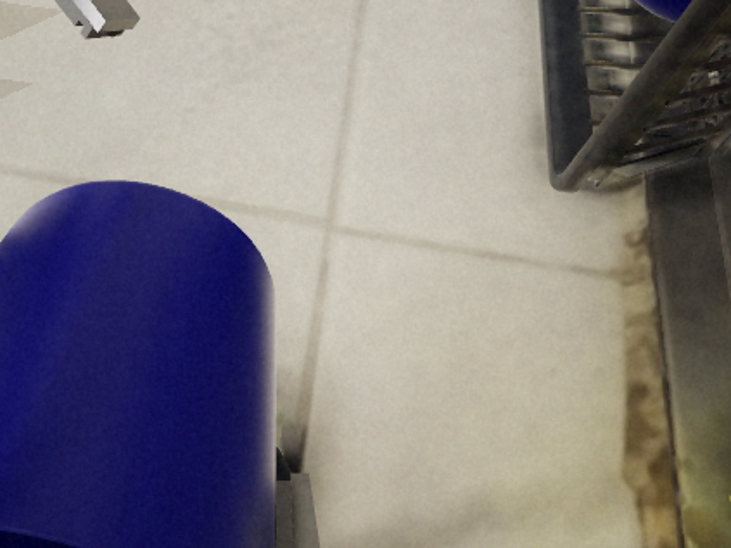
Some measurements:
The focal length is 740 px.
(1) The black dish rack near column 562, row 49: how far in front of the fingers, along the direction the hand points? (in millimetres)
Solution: Roughly 372 millimetres
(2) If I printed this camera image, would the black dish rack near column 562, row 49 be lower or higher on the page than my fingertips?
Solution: Higher
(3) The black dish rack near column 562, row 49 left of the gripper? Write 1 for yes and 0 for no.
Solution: 0
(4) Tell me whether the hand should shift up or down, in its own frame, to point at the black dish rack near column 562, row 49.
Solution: Up
